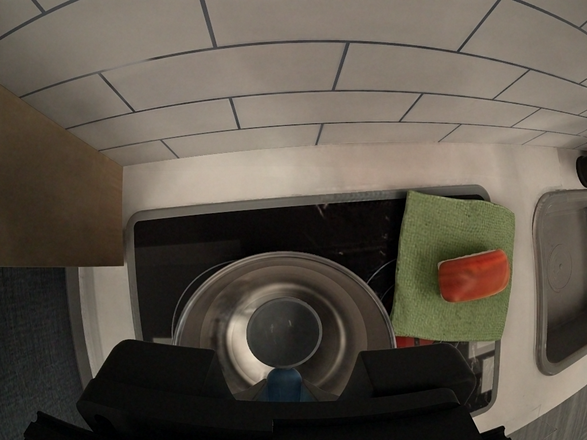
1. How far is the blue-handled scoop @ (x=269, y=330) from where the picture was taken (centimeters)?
14.8 centimetres
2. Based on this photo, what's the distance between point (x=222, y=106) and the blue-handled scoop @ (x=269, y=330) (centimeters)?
11.7 centimetres
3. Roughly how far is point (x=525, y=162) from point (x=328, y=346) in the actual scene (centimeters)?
24.0 centimetres
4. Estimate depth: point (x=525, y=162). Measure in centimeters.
21.7 centimetres
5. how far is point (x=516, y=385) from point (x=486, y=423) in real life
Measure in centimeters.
4.4 centimetres
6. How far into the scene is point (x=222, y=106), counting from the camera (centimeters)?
13.9 centimetres
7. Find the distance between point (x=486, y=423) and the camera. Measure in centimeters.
18.4 centimetres
